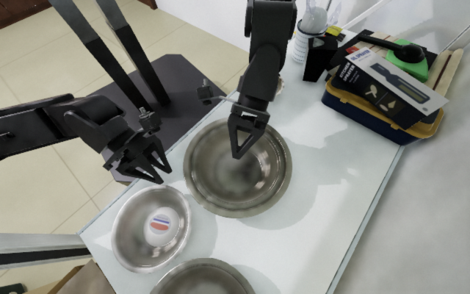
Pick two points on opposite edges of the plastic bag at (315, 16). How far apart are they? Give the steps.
Physical size ≈ 10.5 cm
Edge pixels: (302, 16), (338, 18)
Size in pixels = √((338 − 302)² + (18 − 16)²) = 36 px
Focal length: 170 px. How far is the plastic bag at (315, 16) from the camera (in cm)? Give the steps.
Distance from the camera = focal length × physical size ÷ size in pixels = 170 × 10.5 ÷ 36 = 49.6 cm
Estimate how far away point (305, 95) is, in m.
0.573
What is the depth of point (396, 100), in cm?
39.8
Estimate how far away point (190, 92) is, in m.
0.879
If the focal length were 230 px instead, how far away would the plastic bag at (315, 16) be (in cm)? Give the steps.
Distance from the camera = focal length × physical size ÷ size in pixels = 230 × 10.5 ÷ 36 = 67.1 cm
